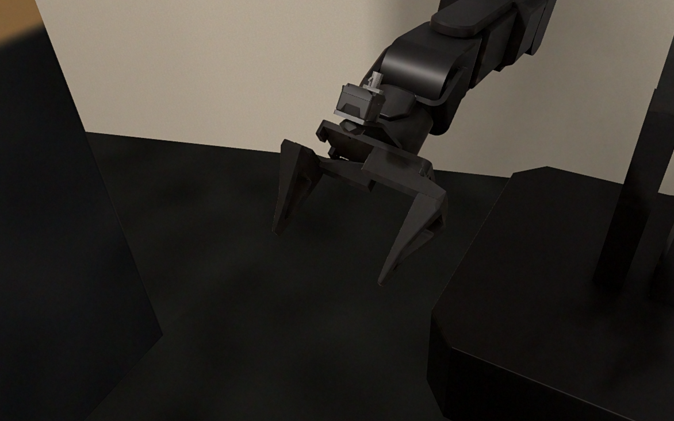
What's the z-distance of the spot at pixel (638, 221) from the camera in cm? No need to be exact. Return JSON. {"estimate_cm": 92}
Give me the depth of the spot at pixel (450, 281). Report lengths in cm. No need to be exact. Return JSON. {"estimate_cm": 105}
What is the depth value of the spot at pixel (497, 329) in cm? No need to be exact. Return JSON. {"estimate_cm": 96}
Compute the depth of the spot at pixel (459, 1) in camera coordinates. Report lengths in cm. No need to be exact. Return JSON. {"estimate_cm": 56}
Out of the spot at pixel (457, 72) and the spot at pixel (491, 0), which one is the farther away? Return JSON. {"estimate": "spot at pixel (491, 0)"}
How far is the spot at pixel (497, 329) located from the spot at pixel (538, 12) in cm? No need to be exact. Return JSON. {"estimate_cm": 53}
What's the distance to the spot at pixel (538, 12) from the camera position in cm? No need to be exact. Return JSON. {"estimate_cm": 64}
